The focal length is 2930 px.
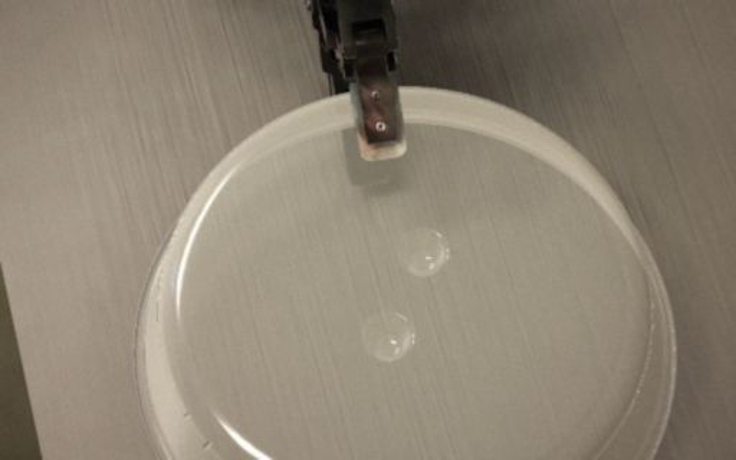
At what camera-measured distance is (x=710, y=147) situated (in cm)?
146.5

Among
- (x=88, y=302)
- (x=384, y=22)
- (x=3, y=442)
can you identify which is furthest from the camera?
(x=3, y=442)

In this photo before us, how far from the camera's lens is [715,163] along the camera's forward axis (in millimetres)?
1460

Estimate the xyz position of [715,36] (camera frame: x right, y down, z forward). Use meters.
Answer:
(0.178, -0.099, 1.503)

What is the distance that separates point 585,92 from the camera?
148.6 centimetres

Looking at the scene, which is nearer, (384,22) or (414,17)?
(384,22)

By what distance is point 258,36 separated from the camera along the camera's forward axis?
1511mm

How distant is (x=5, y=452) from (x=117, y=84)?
0.982 metres

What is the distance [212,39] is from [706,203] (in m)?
0.270

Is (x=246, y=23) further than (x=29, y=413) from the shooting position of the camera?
No

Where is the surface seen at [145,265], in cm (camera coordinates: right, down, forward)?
(-10.9, 1.7, 143.6)

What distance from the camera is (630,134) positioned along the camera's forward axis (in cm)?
147.1

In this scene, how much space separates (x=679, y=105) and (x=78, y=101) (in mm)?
305

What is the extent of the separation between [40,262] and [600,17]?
1.038ft

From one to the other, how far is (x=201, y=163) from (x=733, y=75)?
0.274 meters

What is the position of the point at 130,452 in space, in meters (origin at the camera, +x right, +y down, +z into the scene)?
(-0.112, 0.105, 1.378)

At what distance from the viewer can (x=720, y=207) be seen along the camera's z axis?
1.445 metres

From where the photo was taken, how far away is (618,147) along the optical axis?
1.467 metres

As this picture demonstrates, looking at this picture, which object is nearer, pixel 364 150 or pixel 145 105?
pixel 364 150

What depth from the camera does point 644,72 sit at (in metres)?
1.492

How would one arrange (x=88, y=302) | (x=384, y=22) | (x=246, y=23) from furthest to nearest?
(x=246, y=23) > (x=88, y=302) > (x=384, y=22)

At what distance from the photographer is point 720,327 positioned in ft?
4.618

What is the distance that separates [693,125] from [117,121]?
0.291m
